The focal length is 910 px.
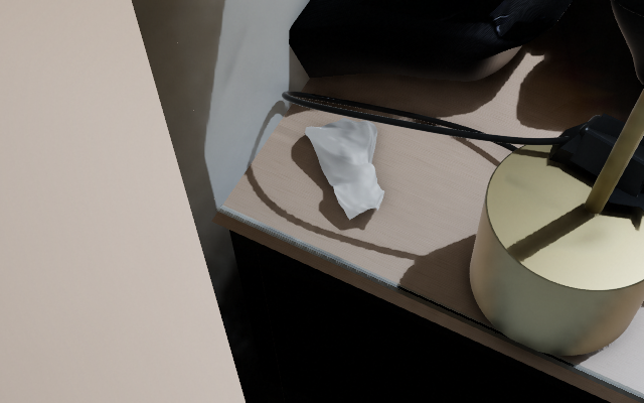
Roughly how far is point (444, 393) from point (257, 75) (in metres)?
0.32

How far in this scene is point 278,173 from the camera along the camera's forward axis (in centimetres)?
73.5

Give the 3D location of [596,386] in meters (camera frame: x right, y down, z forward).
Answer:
(0.190, 0.128, 0.629)

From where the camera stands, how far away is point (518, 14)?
72.2cm

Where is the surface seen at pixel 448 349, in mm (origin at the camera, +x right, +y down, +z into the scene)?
(100, 116, 715)

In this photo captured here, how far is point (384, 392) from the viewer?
2.815 feet

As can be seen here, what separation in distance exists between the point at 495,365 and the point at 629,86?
0.27 metres

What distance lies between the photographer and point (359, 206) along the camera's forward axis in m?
0.69

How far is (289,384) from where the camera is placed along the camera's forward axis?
3.217 ft

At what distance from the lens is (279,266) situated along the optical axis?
0.75 metres

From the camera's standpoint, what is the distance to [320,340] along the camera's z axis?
0.83m

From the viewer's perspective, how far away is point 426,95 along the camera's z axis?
0.77 meters

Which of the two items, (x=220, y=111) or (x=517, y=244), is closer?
(x=517, y=244)

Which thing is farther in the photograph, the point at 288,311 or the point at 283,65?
the point at 288,311

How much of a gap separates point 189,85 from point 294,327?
12.73 inches

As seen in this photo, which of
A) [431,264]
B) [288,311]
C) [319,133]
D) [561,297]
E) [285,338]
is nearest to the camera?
[561,297]

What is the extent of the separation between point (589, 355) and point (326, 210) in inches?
8.82
